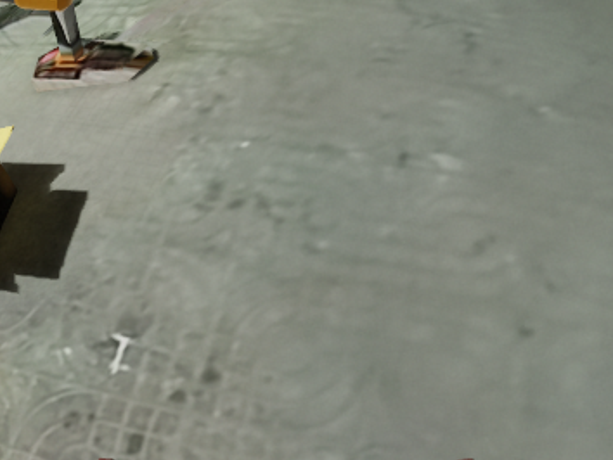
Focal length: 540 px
depth to the handheld blower at x=61, y=73 (cm) = 104.2
measured depth of the spot at pixel x=58, y=66 (cm) = 105.5
viewer distance to the spot at pixel x=73, y=51 (cm) = 103.5
the spot at pixel x=58, y=66 to the handheld blower at x=61, y=73 dist (cm) = 3.0
measured depth of the spot at pixel x=97, y=51 (cm) = 107.6
spatial distance the spot at pixel x=73, y=51 to the spot at pixel x=97, y=51 (cm) = 5.8
